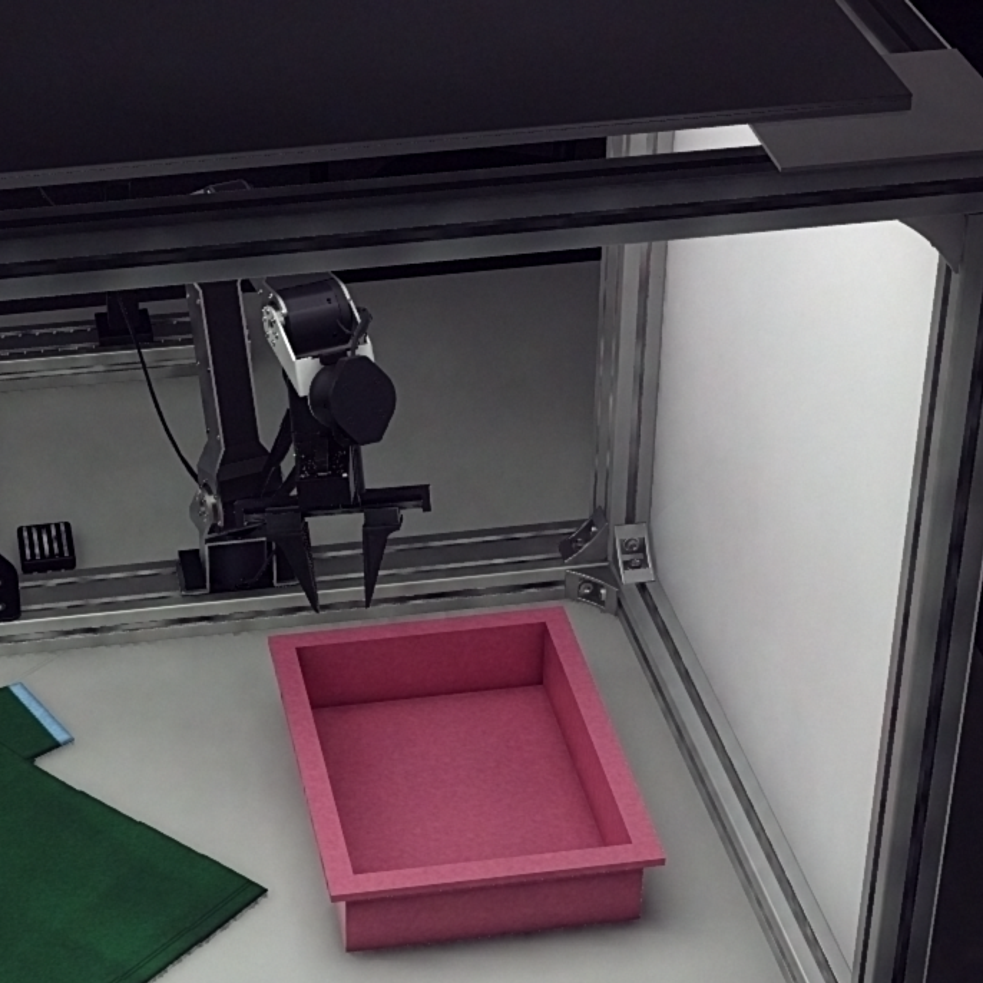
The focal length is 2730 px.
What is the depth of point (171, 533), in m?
2.78
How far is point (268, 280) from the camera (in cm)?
228.8
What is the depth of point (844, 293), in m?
2.01
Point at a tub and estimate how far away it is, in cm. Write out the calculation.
Position in the image: (437, 838)
Endpoints: (305, 794), (624, 758)
Apparent size = sqrt((624 - 305)**2 + (794 - 758)**2) = 321 px
Physical size ~ 27.6 cm
Depth = focal length * physical size / apparent size = 2730 * 27.6 / 321 = 234.7 cm
